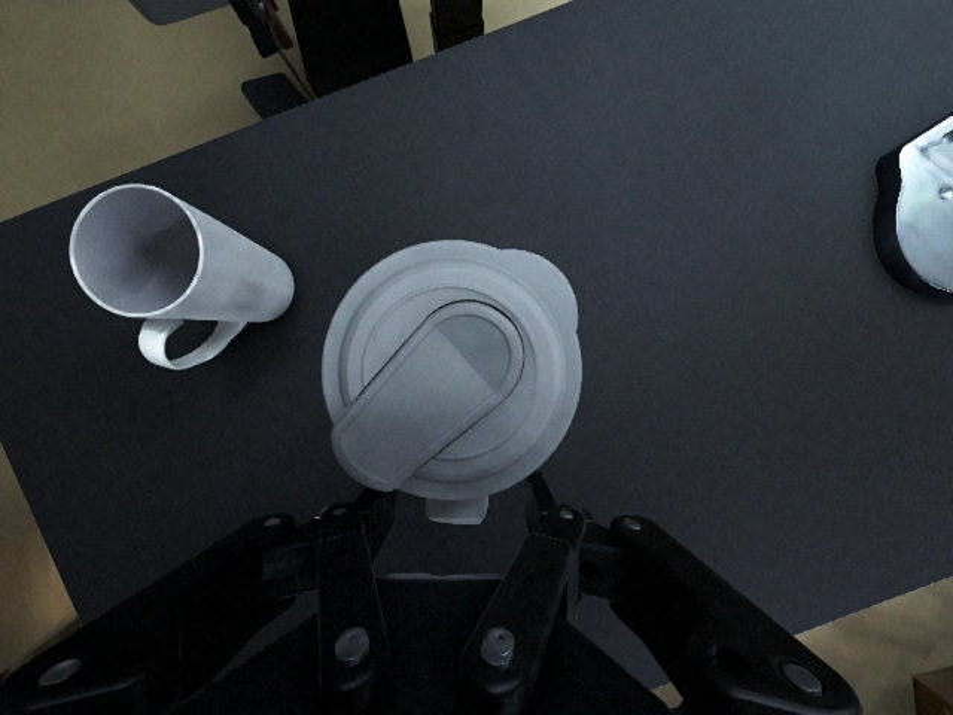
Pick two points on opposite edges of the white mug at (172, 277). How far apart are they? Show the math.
Actual size ≈ 10.0 cm
Edge pixels: (138, 336), (210, 216)
Apparent size = √((210 - 138)² + (336 - 216)²) = 140 px
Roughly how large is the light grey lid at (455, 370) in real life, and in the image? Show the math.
Actual size ≈ 8.6 cm
Edge pixels: (321, 370), (582, 370)
Apparent size = 582 - 321 = 261 px
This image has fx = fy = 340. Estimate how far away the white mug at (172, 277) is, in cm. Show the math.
Distance = focal length · actual size / apparent size = 340 · 10.0 / 140 = 24.3 cm
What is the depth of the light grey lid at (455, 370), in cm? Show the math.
Distance = focal length · actual size / apparent size = 340 · 8.6 / 261 = 11.2 cm
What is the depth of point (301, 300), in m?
0.342
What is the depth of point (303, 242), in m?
0.340
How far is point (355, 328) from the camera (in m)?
0.109
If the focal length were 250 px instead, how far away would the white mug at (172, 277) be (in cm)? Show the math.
Distance = focal length · actual size / apparent size = 250 · 10.0 / 140 = 17.9 cm
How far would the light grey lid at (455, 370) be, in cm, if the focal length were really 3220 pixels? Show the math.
Distance = focal length · actual size / apparent size = 3220 · 8.6 / 261 = 106.1 cm
